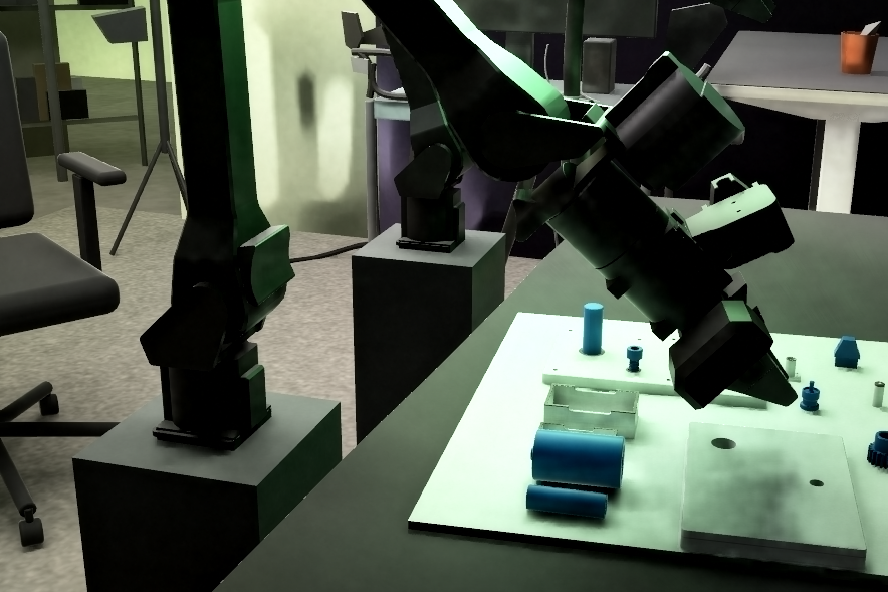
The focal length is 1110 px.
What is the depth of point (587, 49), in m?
2.333
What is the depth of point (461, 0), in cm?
240.0
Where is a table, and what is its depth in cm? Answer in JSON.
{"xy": [813, 77], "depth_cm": 243.7}
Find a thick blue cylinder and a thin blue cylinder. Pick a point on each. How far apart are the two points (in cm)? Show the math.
Thick blue cylinder: pixel (584, 465), depth ≈ 71.0 cm
Thin blue cylinder: pixel (537, 494), depth ≈ 68.8 cm
Gap across the image ≈ 3.3 cm
Depth gap = 71.0 - 68.8 = 2.2 cm
Distance = √(gap across the image² + depth gap²) = √(3.3² + 2.2²) = 4.0 cm
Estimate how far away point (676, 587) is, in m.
0.632
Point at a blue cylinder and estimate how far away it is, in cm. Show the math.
Pixel: (589, 345)
Opposite edges: (591, 354), (593, 302)
Span in pixels = √((593 - 591)² + (354 - 302)²) = 52 px
Actual span ≈ 4.3 cm
Distance = focal length × actual span / span in pixels = 1110 × 4.3 / 52 = 91.8 cm
